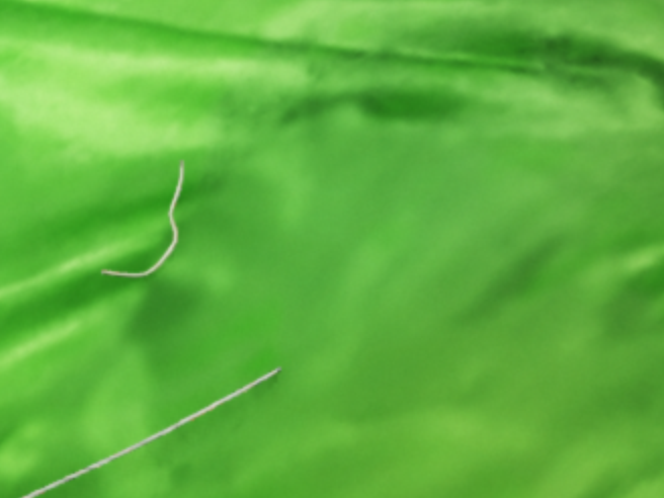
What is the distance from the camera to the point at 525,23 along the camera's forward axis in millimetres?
291

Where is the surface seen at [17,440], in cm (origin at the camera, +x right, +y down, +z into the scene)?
(-8.5, 5.5, 28.1)

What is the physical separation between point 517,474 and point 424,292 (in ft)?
0.20

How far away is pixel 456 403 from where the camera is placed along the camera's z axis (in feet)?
0.81

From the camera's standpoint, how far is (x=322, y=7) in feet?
1.04

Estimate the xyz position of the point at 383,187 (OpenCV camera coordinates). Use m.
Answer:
(0.018, -0.020, 0.280)

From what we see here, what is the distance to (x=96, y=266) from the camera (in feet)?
0.98

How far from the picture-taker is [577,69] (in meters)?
0.28

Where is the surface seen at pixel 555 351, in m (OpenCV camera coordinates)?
(0.066, 0.030, 0.245)

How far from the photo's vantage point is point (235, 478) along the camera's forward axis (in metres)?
0.26

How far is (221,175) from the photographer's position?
0.30 m

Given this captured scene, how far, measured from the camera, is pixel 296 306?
0.27 m

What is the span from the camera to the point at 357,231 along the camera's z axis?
27.6cm
